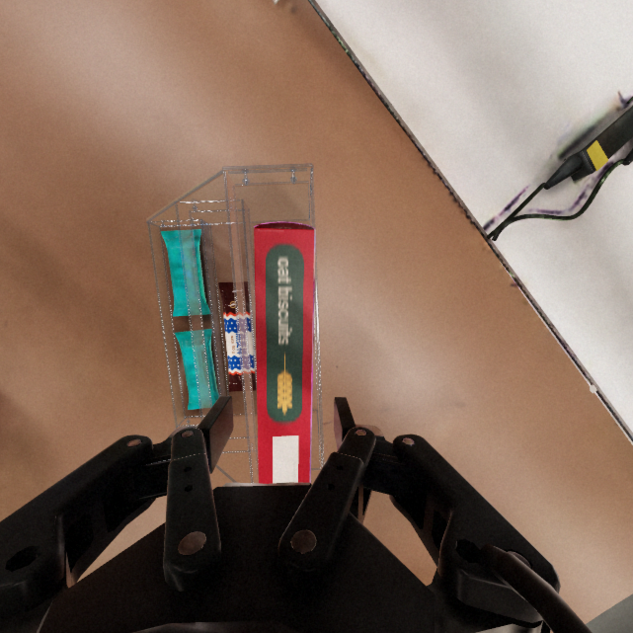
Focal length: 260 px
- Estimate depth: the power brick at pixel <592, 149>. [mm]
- Estimated at 385 millimeters.
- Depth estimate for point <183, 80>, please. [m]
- 0.374 meters from the camera.
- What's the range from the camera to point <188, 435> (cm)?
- It's 10.6 centimeters away.
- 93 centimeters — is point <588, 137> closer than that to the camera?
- Yes.
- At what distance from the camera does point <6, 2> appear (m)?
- Roughly 0.354 meters.
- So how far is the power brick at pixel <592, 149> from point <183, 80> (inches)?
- Best guess: 22.3 inches.
